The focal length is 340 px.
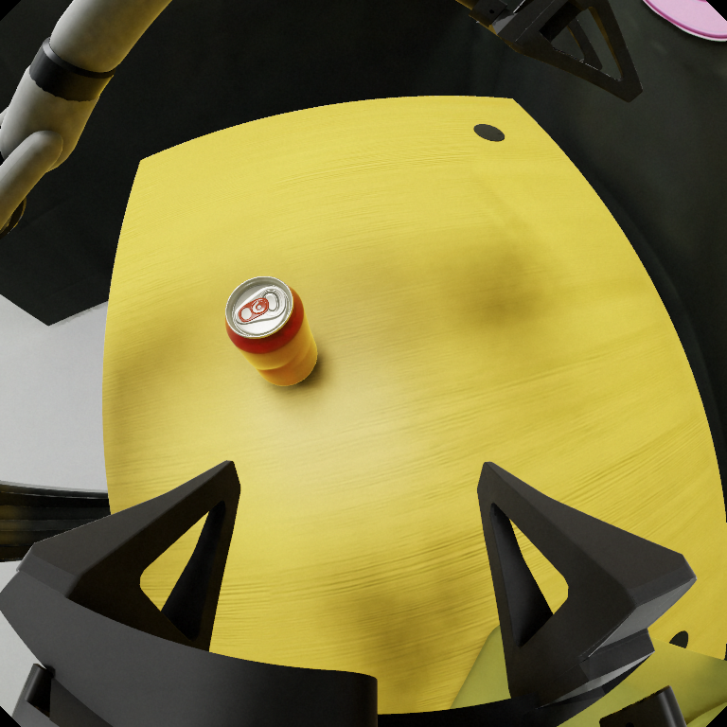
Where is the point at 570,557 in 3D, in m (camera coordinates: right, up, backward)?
(0.042, -0.040, -0.054)

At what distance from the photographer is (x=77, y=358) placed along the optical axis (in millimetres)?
1171

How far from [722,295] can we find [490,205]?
1.374 ft

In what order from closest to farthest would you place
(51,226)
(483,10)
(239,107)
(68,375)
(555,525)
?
(555,525), (483,10), (239,107), (51,226), (68,375)

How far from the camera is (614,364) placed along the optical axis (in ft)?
1.143

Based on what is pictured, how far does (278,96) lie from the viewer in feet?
2.281

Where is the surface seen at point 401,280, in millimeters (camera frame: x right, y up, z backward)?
(44, 95, -385)

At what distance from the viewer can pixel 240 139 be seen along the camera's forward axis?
49.3 centimetres

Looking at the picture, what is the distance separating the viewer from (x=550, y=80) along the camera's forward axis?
1.729ft

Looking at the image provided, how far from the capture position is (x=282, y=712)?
25mm

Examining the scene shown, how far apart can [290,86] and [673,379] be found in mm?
1021

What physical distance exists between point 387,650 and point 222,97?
3.644 ft

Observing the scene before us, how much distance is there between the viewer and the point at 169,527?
0.224 ft

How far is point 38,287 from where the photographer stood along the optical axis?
96.3 cm

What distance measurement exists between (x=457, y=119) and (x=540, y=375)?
488 millimetres

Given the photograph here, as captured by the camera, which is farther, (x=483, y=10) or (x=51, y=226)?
(x=51, y=226)

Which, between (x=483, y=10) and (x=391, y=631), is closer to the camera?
(x=483, y=10)

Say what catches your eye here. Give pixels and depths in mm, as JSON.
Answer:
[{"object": "pop can", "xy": [269, 340], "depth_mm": 246}]
